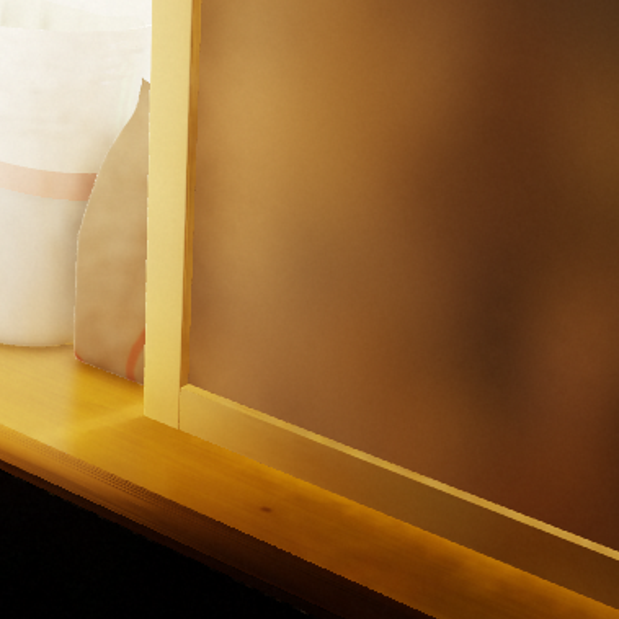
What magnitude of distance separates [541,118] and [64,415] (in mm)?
527

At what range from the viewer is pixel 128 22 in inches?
58.09

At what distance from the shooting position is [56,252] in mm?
1383

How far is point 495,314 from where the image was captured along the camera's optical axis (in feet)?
3.488

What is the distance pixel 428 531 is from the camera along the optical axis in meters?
1.146

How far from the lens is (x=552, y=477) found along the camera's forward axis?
1.074 meters

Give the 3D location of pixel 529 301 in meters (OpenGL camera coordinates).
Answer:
(0.162, 0.006, -1.043)

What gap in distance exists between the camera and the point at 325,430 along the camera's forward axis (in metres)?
1.193

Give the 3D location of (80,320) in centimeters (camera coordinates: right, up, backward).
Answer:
(-21.9, -1.2, -137.9)

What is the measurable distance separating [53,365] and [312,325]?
1.101ft

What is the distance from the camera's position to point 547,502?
1083mm

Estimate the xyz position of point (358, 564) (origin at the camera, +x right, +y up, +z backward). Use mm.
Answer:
(38, -196, -1084)

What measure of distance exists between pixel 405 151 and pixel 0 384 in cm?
48.0

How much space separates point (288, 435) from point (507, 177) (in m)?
0.314

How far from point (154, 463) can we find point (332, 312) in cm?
20.6

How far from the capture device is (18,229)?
1364 millimetres

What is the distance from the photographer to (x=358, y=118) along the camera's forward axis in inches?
42.73
